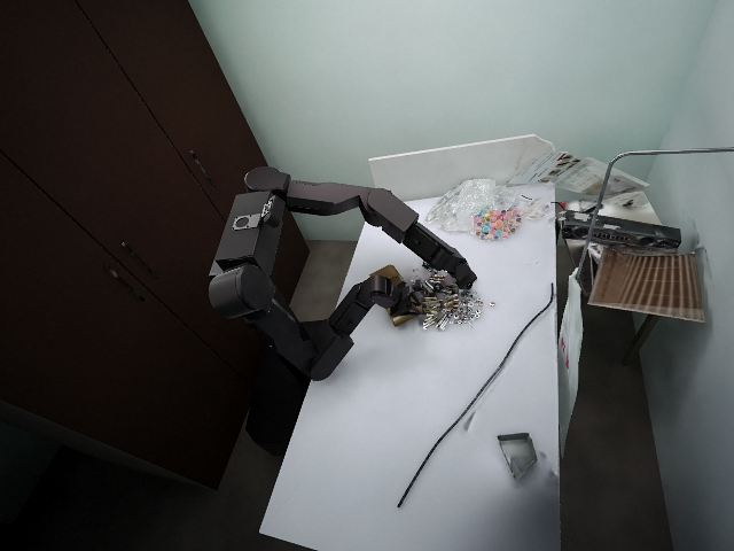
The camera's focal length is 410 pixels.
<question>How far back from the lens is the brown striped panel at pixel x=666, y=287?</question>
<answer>Estimated at 4.5 ft.</answer>
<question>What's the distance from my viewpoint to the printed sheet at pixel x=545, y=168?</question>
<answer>5.4 ft or so.</answer>
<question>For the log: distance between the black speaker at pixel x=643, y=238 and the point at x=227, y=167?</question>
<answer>They're about 5.6 ft apart.</answer>
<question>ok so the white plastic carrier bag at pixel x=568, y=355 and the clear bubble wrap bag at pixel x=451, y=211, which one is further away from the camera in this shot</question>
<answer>The clear bubble wrap bag is deeper.</answer>
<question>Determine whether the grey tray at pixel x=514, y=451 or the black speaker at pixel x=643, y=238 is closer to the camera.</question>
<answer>The nearer one is the grey tray.</answer>
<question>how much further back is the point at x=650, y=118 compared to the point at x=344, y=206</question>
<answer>Estimated 1.3 ft.</answer>
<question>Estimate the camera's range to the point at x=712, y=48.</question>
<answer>I'd say 4.5 ft.</answer>
